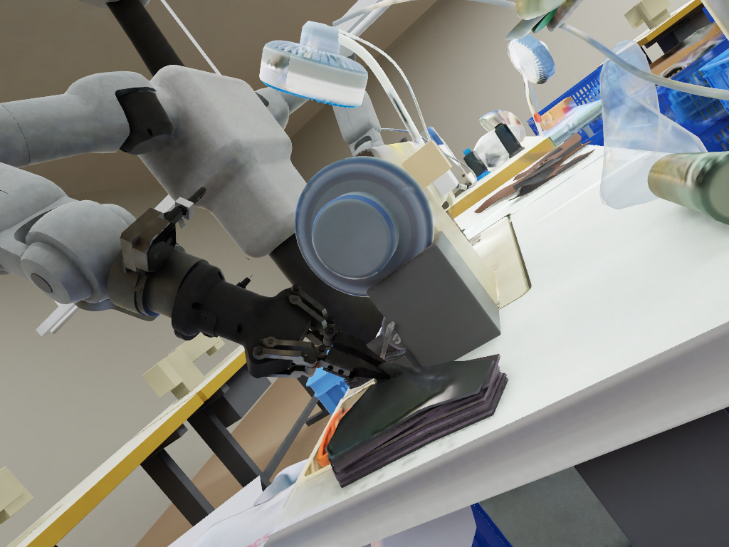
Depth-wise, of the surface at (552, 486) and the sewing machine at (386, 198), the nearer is the sewing machine at (386, 198).
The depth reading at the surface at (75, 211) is 39.5 cm.
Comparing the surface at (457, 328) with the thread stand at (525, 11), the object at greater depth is the surface at (457, 328).
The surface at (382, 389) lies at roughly 40.3 cm from the camera.
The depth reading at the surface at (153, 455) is 190.1 cm.
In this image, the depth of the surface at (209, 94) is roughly 84.2 cm.
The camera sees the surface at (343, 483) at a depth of 35.8 cm.
